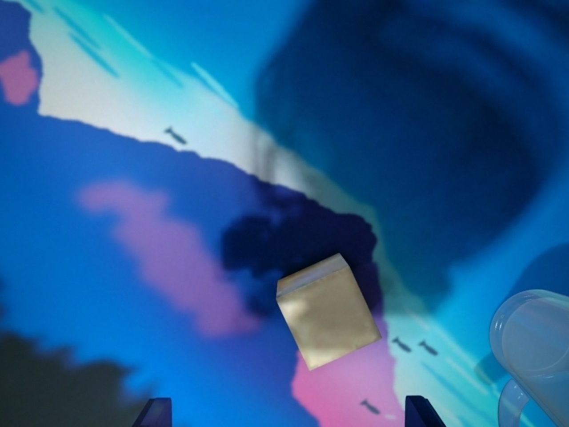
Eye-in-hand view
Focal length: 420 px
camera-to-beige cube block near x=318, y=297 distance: 0.262 metres
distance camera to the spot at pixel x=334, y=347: 0.264 metres
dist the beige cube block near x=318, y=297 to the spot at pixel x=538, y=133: 0.200 metres
